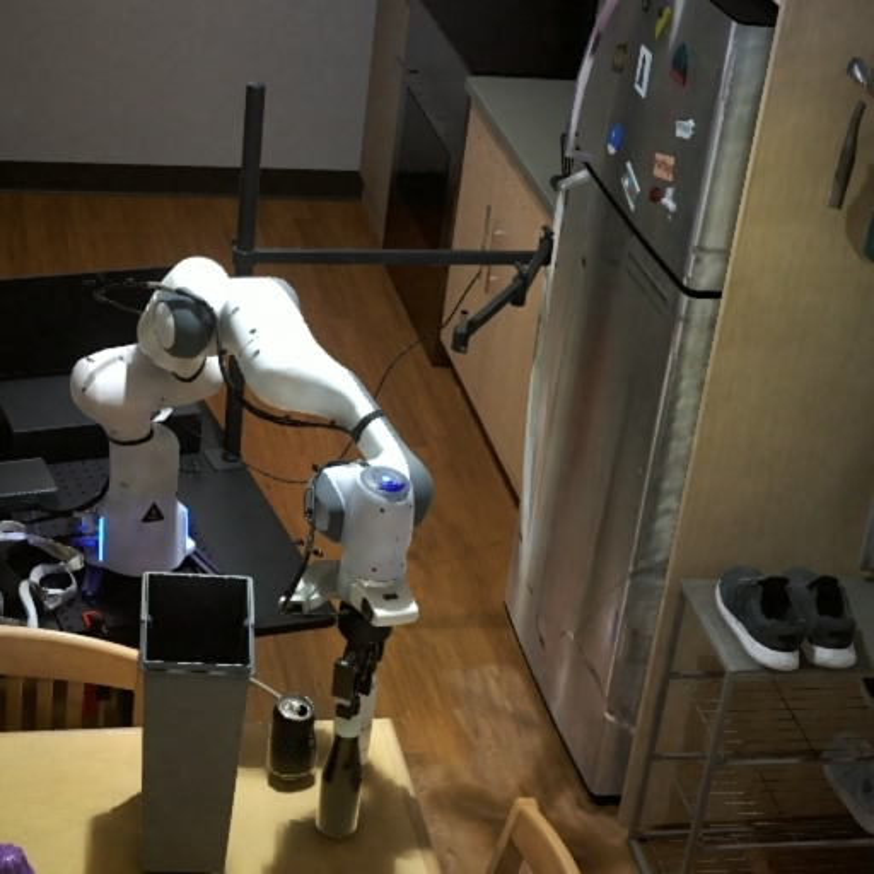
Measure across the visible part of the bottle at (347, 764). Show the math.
Real span ≈ 5.2 cm
Edge pixels: (324, 762), (361, 766)
Apparent span = sqrt((361 - 324)^2 + (766 - 762)^2) = 37 px
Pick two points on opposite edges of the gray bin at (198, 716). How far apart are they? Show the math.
Real span ≈ 13.2 cm
Edge pixels: (141, 721), (243, 724)
Apparent span = sqrt((243 - 141)^2 + (724 - 721)^2) = 102 px
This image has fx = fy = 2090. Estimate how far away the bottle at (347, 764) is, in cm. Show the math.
Distance from the camera = focal length * real span / apparent span = 2090 * 5.2 / 37 = 293.7 cm
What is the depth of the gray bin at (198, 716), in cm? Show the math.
Distance from the camera = focal length * real span / apparent span = 2090 * 13.2 / 102 = 270.5 cm
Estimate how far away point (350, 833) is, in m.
2.96
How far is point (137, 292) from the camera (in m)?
3.85
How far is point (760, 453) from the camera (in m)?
3.90
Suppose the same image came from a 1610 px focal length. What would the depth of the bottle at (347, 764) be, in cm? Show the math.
Distance from the camera = focal length * real span / apparent span = 1610 * 5.2 / 37 = 226.3 cm
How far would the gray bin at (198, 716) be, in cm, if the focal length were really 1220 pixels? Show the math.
Distance from the camera = focal length * real span / apparent span = 1220 * 13.2 / 102 = 157.9 cm
